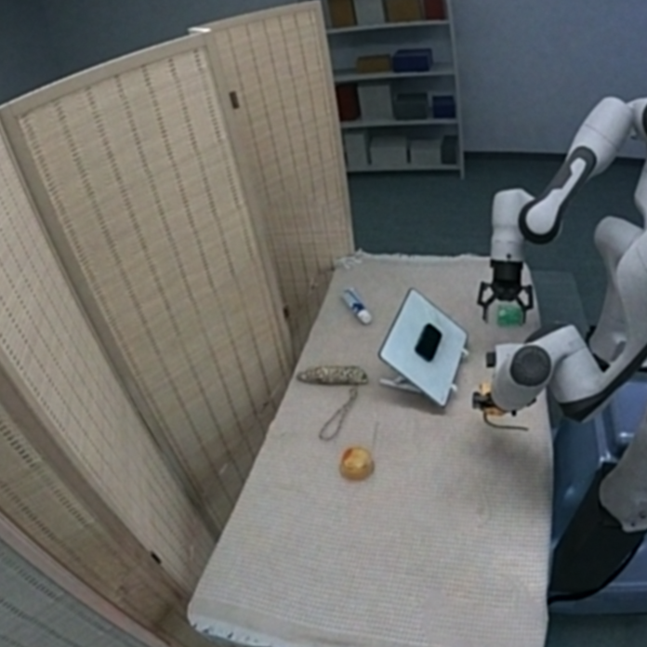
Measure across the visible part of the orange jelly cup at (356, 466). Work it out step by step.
Physical size ≈ 8.6 cm
Edges: (352, 482), (362, 447)
Size in the image = √((362 − 352)² + (482 − 447)²) = 36 px
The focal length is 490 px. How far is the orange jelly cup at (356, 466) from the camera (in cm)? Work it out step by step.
Depth = focal length × physical size / size in the image = 490 × 8.6 / 36 = 117.1 cm
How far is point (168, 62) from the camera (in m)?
0.93
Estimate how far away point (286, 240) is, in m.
1.90
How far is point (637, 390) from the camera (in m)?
1.02
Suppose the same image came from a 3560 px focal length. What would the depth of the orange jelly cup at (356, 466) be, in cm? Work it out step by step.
Depth = focal length × physical size / size in the image = 3560 × 8.6 / 36 = 850.4 cm
